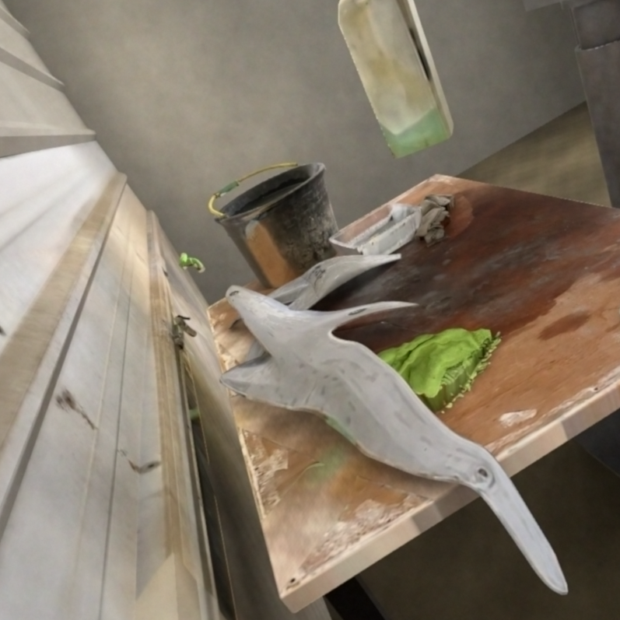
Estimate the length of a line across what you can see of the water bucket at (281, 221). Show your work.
Actual size ~ 24.1 cm
Edge pixels: (234, 245), (329, 197)
Size in pixels = sqrt((329 - 234)**2 + (245 - 197)**2) = 106 px
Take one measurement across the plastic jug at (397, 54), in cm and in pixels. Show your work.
Actual size ~ 9.0 cm
Edge pixels: (356, 68), (427, 45)
Size in pixels = sqrt((427 - 356)**2 + (68 - 45)**2) = 75 px
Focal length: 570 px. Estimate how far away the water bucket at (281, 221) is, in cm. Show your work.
Depth = focal length * actual size / size in pixels = 570 * 24.1 / 106 = 129.6 cm
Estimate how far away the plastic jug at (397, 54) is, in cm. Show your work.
Depth = focal length * actual size / size in pixels = 570 * 9.0 / 75 = 68.4 cm
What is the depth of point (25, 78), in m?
2.03
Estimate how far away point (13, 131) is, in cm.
118.0
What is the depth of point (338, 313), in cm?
99.3
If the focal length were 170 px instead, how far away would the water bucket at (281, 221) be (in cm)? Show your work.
Depth = focal length * actual size / size in pixels = 170 * 24.1 / 106 = 38.7 cm
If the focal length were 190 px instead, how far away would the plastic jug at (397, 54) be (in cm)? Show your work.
Depth = focal length * actual size / size in pixels = 190 * 9.0 / 75 = 22.8 cm
